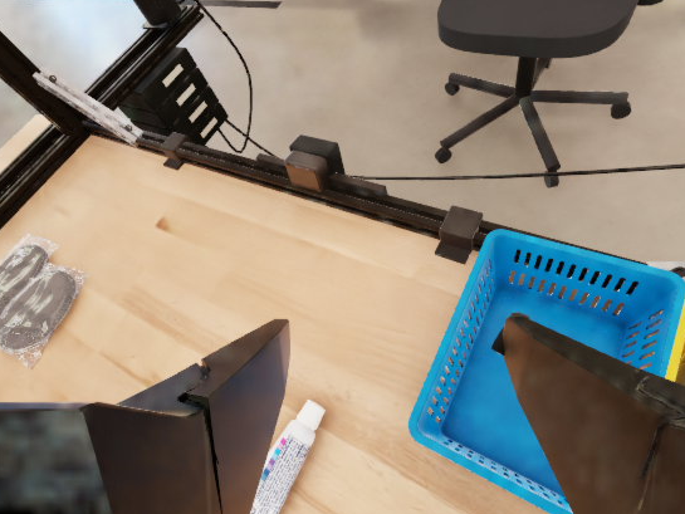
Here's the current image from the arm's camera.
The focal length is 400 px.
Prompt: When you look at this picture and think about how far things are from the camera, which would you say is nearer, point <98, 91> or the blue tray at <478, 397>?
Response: The blue tray at <478, 397>.

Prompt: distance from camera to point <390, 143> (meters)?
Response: It's 1.585 meters away.

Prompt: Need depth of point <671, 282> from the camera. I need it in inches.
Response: The depth is 9.4 inches.

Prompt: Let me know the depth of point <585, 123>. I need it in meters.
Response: The camera is 1.400 meters from point <585, 123>.

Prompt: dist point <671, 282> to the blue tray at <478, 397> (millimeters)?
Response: My estimate is 137 millimeters.

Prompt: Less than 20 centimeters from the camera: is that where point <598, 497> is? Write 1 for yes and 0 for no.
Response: 1

